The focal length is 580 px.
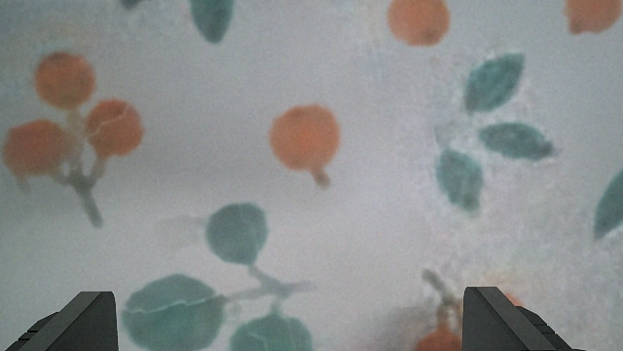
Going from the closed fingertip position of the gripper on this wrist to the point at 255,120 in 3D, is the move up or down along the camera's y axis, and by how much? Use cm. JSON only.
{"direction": "up", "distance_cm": 5.7}

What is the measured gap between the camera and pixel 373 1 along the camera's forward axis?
0.215 m

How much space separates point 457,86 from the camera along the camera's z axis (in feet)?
0.716

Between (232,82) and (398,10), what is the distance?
0.067 m

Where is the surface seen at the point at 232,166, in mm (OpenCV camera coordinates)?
(-29, -3, 217)

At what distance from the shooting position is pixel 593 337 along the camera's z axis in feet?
0.747

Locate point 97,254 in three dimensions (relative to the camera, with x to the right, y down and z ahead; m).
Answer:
(-0.079, 0.030, 0.217)

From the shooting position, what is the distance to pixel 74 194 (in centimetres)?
21.5

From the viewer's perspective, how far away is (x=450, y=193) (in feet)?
0.725

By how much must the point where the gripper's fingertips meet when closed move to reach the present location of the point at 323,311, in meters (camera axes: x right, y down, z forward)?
(0.010, 0.016, 0.073)

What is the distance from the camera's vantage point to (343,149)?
0.715 feet

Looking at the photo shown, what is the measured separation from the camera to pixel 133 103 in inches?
8.40

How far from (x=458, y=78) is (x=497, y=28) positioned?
24mm

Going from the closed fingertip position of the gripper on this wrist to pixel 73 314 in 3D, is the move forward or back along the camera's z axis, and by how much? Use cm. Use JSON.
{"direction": "back", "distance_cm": 2.5}

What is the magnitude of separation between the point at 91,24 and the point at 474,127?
0.477 ft

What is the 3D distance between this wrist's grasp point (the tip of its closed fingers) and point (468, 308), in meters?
0.044

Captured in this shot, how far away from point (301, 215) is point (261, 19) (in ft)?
0.242

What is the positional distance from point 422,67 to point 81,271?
0.486ft

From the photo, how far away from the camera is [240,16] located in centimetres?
21.3

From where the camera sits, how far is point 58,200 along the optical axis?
21.5cm

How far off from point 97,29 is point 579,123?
0.182 metres

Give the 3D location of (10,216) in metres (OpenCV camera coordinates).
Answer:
(-0.111, 0.015, 0.215)
